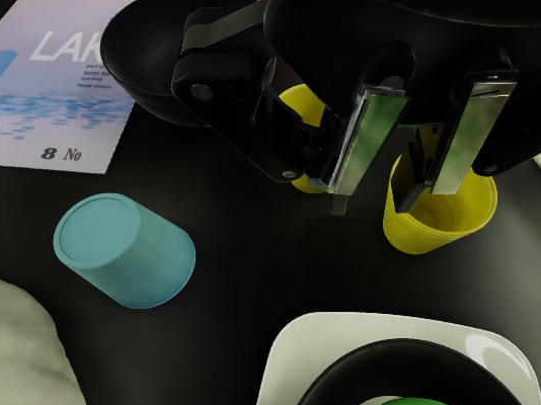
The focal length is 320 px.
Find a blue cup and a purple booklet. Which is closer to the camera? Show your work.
Blue cup: at (146, 251), depth ≈ 21.9 cm
Purple booklet: at (63, 88), depth ≈ 37.1 cm
Depths: 21.9 < 37.1
Closer to the camera: blue cup
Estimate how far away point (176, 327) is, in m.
0.260
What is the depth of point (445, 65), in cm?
8.0
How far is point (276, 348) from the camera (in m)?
0.237
